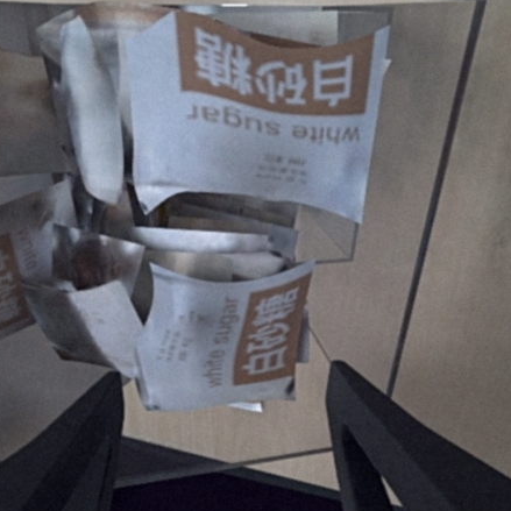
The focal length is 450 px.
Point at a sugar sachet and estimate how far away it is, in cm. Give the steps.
Position in the image: (93, 98)
Edges: (77, 16), (108, 203)
Size in pixels = √((108 − 77)² + (203 − 16)²) = 190 px
True size ≈ 4.7 cm
Distance = focal length × true size ÷ size in pixels = 450 × 4.7 ÷ 190 = 11.1 cm
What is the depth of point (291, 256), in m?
0.176
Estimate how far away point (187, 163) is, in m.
0.115
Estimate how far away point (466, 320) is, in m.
0.329
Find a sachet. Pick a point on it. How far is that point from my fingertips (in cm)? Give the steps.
Where the fingertips would meet: at (225, 384), depth ≈ 11.3 cm
Sachet: at (227, 321), depth ≈ 13.6 cm
Forward = object depth − fingertip depth = 13.6 − 11.3 = 2.3 cm
Right of the fingertips ≈ 0.0 cm
Down from the fingertips ≈ -1.2 cm
Distance = √(forward² + right² + down²) = √(2.3² + 0.0² + (-1.2)²) = 2.6 cm
